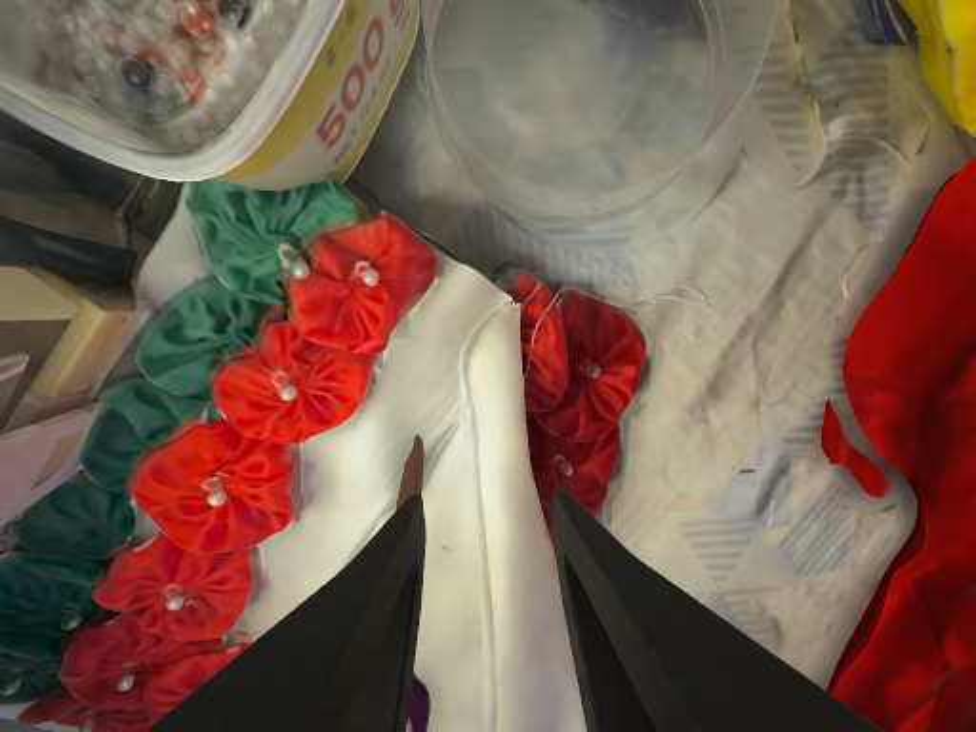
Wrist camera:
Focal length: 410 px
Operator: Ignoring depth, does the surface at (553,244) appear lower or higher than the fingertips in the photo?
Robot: higher
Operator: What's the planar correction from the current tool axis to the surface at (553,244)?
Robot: 3.6 cm to the right, 4.9 cm up
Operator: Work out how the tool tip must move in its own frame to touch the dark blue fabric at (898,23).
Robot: 18.6 cm to the right, 14.1 cm up, 14.2 cm forward
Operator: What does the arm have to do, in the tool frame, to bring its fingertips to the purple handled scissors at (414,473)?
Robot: 3.1 cm to the left, 4.1 cm down, 6.5 cm forward
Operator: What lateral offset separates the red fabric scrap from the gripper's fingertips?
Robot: 17.6 cm to the right
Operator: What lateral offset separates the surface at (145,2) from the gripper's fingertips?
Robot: 10.5 cm to the left
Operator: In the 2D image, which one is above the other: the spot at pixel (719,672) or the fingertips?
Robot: the fingertips
